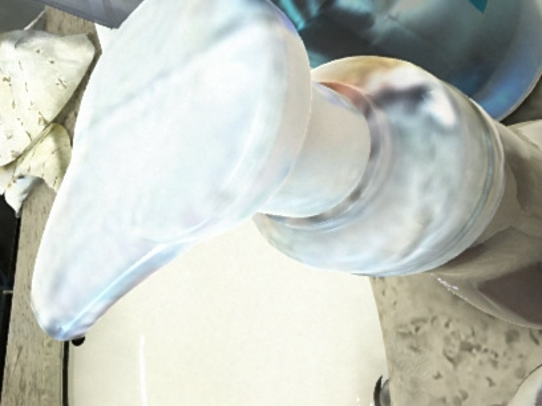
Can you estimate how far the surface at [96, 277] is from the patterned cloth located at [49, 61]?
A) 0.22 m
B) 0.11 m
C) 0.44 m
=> C)
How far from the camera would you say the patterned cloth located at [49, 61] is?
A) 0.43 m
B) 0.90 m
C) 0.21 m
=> A)
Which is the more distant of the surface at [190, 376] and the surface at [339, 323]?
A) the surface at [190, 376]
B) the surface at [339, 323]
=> A)
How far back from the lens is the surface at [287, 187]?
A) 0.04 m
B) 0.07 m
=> B)
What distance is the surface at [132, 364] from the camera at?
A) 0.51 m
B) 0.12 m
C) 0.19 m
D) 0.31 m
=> A)
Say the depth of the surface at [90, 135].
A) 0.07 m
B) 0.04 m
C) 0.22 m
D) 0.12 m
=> A)
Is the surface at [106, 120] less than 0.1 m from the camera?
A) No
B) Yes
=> B)
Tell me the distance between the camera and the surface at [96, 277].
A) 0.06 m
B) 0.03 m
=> A)
